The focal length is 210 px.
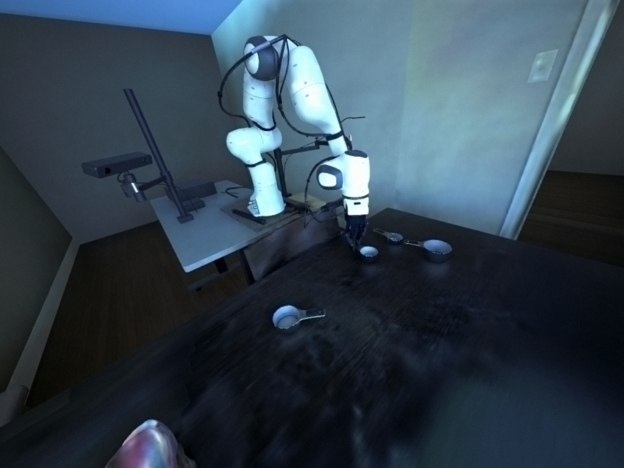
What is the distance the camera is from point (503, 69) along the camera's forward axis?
1104 mm

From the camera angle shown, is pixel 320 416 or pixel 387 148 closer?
pixel 320 416

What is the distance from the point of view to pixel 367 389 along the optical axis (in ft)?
1.383

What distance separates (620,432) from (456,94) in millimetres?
1567

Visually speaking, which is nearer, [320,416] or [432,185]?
[320,416]

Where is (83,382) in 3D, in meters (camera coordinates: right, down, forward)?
(-0.541, 0.351, 0.494)

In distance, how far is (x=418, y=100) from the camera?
145.2 cm

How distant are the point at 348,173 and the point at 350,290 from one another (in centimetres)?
36.3

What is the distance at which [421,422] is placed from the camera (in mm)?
369

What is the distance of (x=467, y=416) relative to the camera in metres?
0.370

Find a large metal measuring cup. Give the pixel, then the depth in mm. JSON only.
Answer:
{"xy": [437, 254], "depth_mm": 700}

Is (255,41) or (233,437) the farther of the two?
(255,41)

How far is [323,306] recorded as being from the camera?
2.014 ft

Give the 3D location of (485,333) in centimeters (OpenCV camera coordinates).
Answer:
(40.9, 23.5, 49.4)

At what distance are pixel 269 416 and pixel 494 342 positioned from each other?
0.511 metres

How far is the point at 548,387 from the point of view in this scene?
39.2 centimetres

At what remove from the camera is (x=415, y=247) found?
2.677 feet

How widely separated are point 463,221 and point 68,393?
202.9cm
